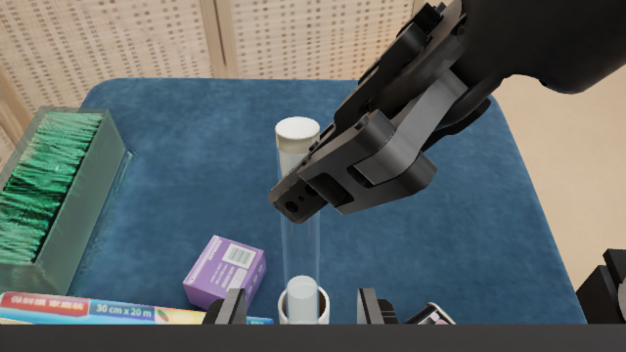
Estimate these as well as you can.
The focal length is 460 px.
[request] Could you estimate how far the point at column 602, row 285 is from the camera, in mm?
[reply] In camera coordinates, the point at column 602, row 285 has a depth of 563 mm.
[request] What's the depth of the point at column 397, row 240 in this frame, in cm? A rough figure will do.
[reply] The camera is separated from the point at column 397, row 240 by 60 cm.
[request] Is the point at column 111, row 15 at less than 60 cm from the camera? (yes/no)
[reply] no
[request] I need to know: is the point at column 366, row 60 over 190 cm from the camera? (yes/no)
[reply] no
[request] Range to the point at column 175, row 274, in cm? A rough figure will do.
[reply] The z-distance from the camera to the point at column 175, row 274 is 56 cm.
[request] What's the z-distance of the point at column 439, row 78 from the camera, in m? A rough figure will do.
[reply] The distance from the camera to the point at column 439, row 78 is 0.14 m.
